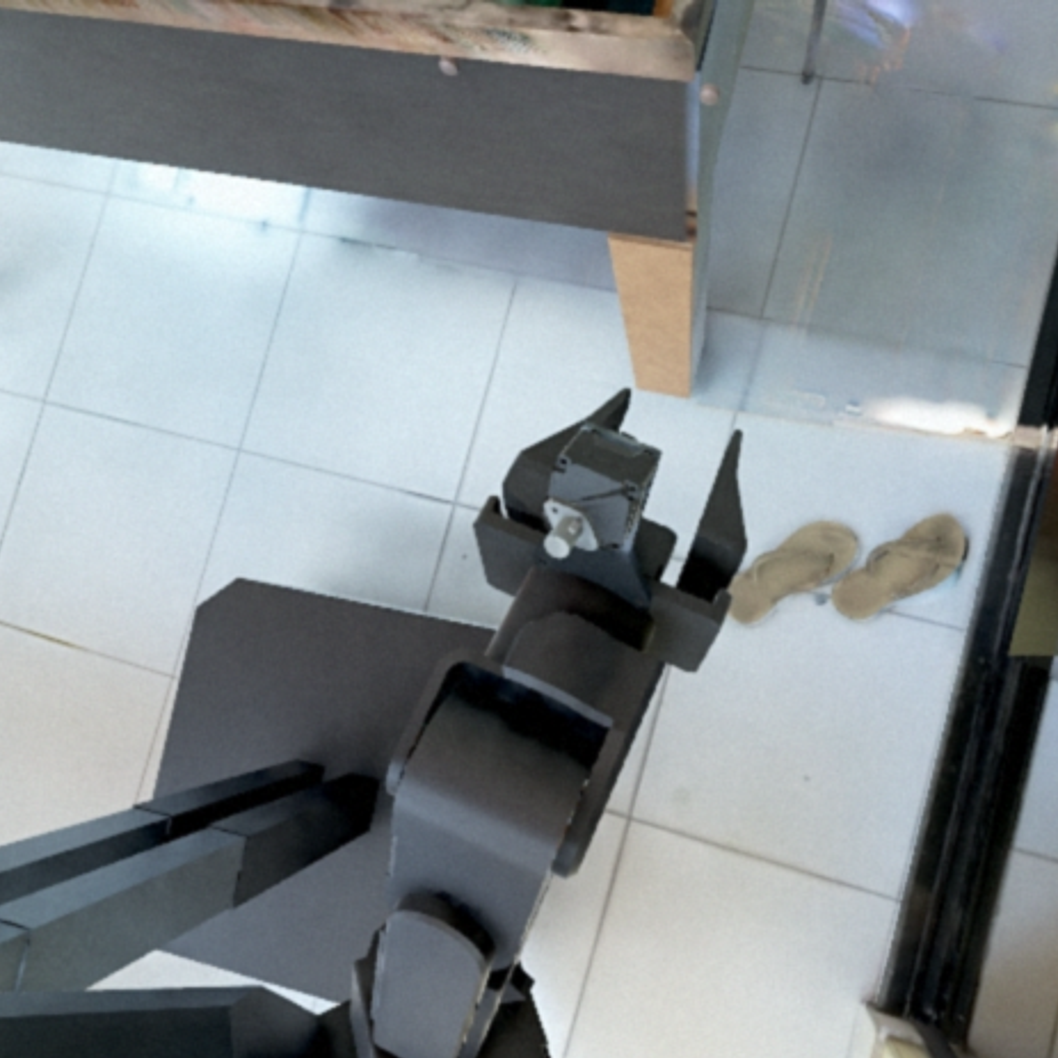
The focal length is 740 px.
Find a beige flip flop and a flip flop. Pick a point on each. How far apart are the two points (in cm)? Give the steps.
Beige flip flop: pixel (771, 583), depth ≈ 131.9 cm
Flip flop: pixel (924, 558), depth ≈ 128.5 cm
Difference in the image plane ≈ 26.2 cm
Depth difference = 131.9 - 128.5 = 3.4 cm
Distance = √(difference in the image plane² + depth difference²) = √(26.2² + 3.4²) = 26.4 cm
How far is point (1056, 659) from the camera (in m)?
1.245
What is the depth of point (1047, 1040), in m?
1.197
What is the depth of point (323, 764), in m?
1.159
